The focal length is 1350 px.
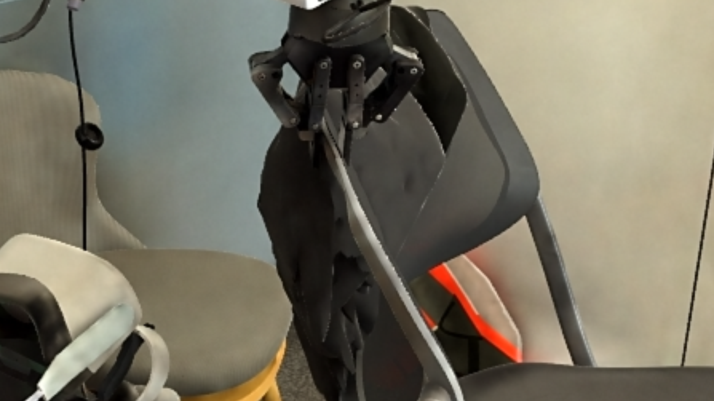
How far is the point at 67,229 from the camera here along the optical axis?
241.4cm

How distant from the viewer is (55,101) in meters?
2.320

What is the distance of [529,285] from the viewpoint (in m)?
2.806

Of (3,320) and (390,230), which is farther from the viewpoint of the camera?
(3,320)

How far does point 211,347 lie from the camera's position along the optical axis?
2.089 m

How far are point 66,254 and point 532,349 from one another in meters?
1.738

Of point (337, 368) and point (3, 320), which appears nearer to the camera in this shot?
point (337, 368)

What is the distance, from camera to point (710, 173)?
2.483 m

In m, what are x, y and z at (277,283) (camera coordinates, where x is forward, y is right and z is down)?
(2.301, -0.137, 0.142)

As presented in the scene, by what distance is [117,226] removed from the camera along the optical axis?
2.453 metres

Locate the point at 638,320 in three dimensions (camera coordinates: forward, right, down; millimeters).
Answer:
(2669, 552, 235)

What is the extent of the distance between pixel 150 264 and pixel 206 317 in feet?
0.770

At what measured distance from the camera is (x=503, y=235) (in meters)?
2.810

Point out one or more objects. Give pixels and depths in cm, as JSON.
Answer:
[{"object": "headset", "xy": [39, 294], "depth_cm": 122.7}]

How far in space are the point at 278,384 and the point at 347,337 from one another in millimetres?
1744

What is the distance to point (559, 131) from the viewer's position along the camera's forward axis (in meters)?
2.654
